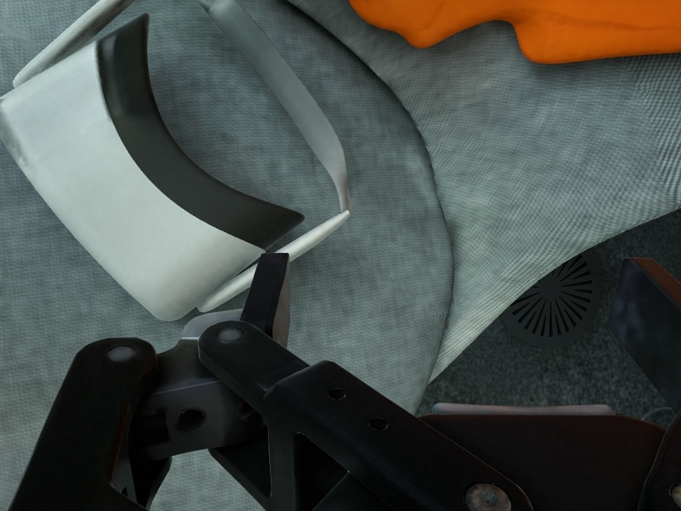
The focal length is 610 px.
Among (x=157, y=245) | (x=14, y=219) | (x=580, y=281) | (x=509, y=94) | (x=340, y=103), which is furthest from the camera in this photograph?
(x=580, y=281)

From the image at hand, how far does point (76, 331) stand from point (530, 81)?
353 millimetres

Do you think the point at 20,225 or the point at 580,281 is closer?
the point at 20,225

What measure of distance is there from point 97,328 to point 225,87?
0.196 metres

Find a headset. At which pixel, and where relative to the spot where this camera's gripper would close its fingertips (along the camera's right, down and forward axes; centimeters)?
(114, 170), offset (-15.8, -5.2, 17.7)

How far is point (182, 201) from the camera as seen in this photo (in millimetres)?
360

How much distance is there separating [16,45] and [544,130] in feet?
1.216

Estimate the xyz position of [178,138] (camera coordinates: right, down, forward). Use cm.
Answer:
(-11.7, -8.4, 44.2)

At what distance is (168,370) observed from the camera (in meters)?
0.112

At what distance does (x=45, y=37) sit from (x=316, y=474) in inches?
16.84

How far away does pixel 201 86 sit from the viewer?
0.450 meters

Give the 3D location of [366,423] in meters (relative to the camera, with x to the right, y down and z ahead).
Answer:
(0.004, 0.023, 0.085)

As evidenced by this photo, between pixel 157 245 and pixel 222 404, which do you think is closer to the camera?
pixel 222 404

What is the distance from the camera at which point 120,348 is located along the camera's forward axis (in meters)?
0.109

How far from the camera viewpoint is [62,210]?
0.342 meters

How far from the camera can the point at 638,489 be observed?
3.30 inches

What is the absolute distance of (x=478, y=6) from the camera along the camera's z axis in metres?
0.376

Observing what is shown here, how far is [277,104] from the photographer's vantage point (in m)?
0.472
